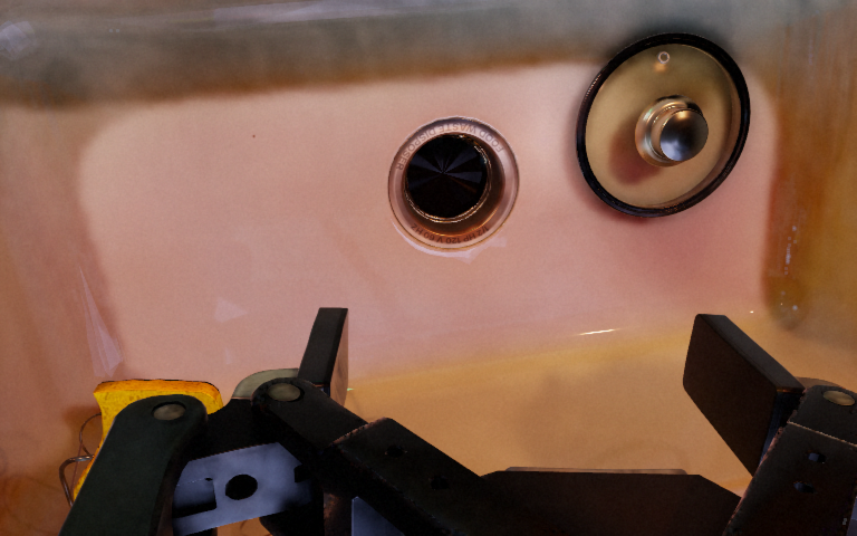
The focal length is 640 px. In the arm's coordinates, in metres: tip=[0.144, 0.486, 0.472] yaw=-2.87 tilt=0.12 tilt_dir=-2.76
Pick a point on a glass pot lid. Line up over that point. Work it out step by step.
Glass pot lid: pixel (672, 134)
Spot straight below the gripper: (382, 133)
Gap right in the image: about 0.225 m
Gap up in the image: about 0.011 m
Image right, in the arm's axes = (cos(yaw), sin(yaw)) = (cos(-2.87), sin(-2.87)) = (-0.963, -0.268)
Image up, in the arm's axes = (-sin(yaw), cos(yaw)) = (0.268, -0.963)
Move = gap right * image right + gap up * image up = 0.225 * (-0.963, -0.268) + 0.011 * (0.268, -0.963) = (-0.214, -0.071) m
Goal = tip + move = (0.144, 0.486) + (-0.214, -0.071) = (-0.070, 0.415) m
Distance to move = sqrt((-0.214)^2 + (-0.071)^2) = 0.225 m
Already lined up (within 0.02 m)? 0.225 >= 0.02, so no
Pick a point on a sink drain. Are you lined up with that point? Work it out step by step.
Sink drain: pixel (475, 181)
Spot straight below the gripper: (382, 133)
Gap right in the image: about 0.094 m
Gap up in the image: about -0.050 m
Image right, in the arm's axes = (cos(yaw), sin(yaw)) = (cos(-2.87), sin(-2.87)) = (-0.963, -0.268)
Image up, in the arm's axes = (-sin(yaw), cos(yaw)) = (0.268, -0.963)
Move = gap right * image right + gap up * image up = 0.094 * (-0.963, -0.268) + (-0.050) * (0.268, -0.963) = (-0.104, 0.023) m
Goal = tip + move = (0.144, 0.486) + (-0.104, 0.023) = (0.040, 0.509) m
Distance to move = sqrt((-0.104)^2 + 0.023^2) = 0.107 m
Lined up (within 0.02 m)? 0.107 >= 0.02, so no
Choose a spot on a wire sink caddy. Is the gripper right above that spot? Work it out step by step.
Wire sink caddy: pixel (61, 474)
Spot straight below the gripper: (382, 133)
Gap right in the image: about -0.220 m
Gap up in the image: about -0.197 m
Image right, in the arm's axes = (cos(yaw), sin(yaw)) = (cos(-2.87), sin(-2.87)) = (-0.963, -0.268)
Image up, in the arm's axes = (-sin(yaw), cos(yaw)) = (0.268, -0.963)
Move = gap right * image right + gap up * image up = -0.220 * (-0.963, -0.268) + (-0.197) * (0.268, -0.963) = (0.159, 0.249) m
Goal = tip + move = (0.144, 0.486) + (0.159, 0.249) = (0.303, 0.735) m
Distance to move = sqrt(0.159^2 + 0.249^2) = 0.295 m
Lined up (within 0.02 m)? 0.295 >= 0.02, so no
